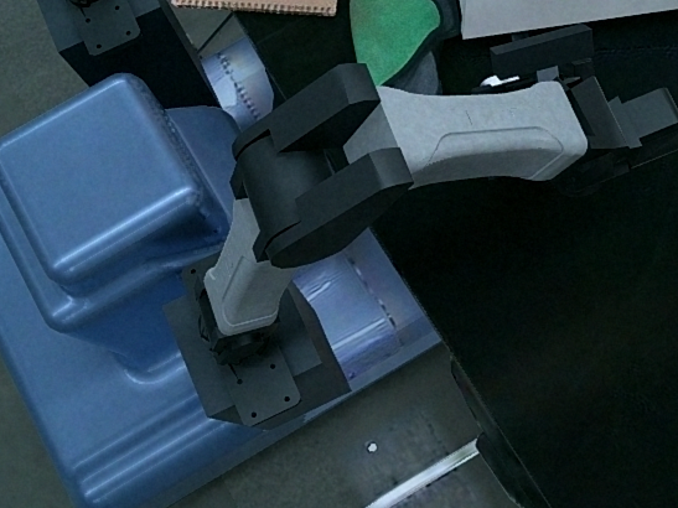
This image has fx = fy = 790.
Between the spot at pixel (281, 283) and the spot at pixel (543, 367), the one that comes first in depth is the spot at pixel (281, 283).
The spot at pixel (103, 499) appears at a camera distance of 1212 millimeters.
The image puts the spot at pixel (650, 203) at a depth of 887 millimeters.
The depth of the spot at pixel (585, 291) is 870 millimeters.
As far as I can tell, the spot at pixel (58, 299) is 984 millimeters from the camera.
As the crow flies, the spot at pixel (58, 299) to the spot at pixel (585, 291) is 626 millimeters.
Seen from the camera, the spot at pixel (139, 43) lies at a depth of 1074 millimeters.
